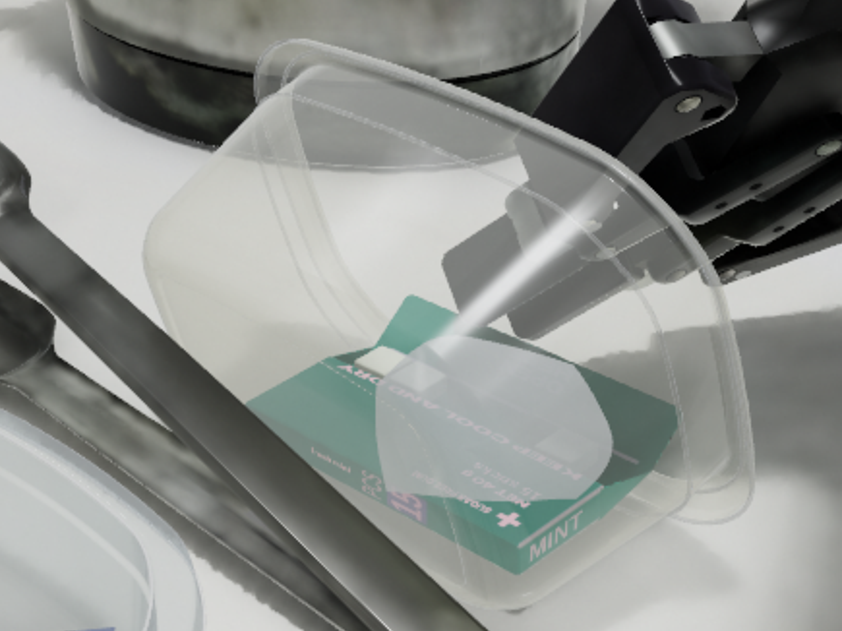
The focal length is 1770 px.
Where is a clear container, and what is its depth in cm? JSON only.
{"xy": [500, 260], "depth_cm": 36.9}
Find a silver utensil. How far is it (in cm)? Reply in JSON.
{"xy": [326, 542], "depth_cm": 40.8}
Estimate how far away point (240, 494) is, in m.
0.418
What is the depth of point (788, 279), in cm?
52.5
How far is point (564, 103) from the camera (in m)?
0.399
